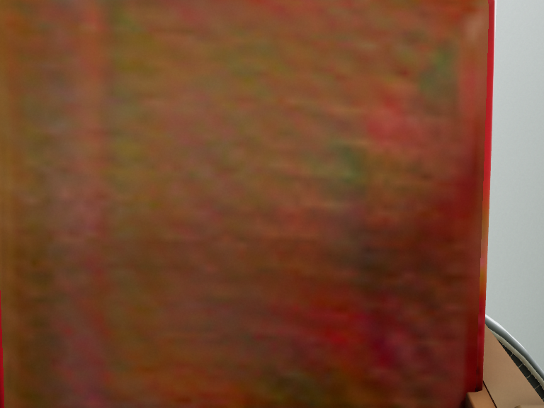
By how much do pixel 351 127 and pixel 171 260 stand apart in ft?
0.098

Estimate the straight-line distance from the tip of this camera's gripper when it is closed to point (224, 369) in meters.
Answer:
0.026

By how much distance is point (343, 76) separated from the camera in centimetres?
10.7

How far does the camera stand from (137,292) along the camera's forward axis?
10.9cm

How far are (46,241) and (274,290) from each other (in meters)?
0.031

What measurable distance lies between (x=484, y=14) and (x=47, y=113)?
5.8cm

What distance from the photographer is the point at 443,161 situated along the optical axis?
10.9cm

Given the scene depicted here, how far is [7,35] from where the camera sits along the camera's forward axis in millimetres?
105

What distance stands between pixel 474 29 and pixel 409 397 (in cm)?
5.0

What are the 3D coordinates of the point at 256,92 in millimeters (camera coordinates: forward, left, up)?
(107, 2, 15)

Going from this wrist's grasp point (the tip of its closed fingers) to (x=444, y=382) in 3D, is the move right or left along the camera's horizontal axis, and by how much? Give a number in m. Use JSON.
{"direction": "right", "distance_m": 0.030}

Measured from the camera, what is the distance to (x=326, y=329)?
111 millimetres

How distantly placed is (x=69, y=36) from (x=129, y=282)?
0.033 metres

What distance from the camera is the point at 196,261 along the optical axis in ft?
0.358

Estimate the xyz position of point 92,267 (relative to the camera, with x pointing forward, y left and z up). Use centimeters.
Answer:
(10.9, 2.4, -0.9)

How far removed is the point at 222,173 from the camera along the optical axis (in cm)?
10.8

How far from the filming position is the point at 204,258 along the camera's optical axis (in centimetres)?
10.9

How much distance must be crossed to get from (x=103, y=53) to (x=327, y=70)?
29 millimetres

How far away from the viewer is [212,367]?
111 millimetres

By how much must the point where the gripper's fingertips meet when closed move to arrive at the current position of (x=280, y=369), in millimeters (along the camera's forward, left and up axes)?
(-26, -7, 0)

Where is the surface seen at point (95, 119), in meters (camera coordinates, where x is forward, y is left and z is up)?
(0.106, 0.023, 0.011)
